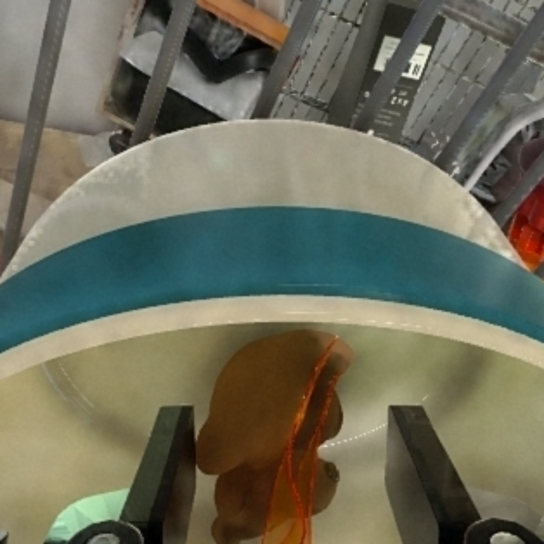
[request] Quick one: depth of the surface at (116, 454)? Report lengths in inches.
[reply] roughly 6.1 inches
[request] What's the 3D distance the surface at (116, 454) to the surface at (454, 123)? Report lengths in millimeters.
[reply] roughly 839 millimeters
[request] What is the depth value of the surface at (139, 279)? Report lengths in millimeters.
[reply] roughly 56 millimeters
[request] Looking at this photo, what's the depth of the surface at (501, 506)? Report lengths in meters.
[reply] roughly 0.095 meters
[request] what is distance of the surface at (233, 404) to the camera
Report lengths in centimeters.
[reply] roughly 12.7 centimeters
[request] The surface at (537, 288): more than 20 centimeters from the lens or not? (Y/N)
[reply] N
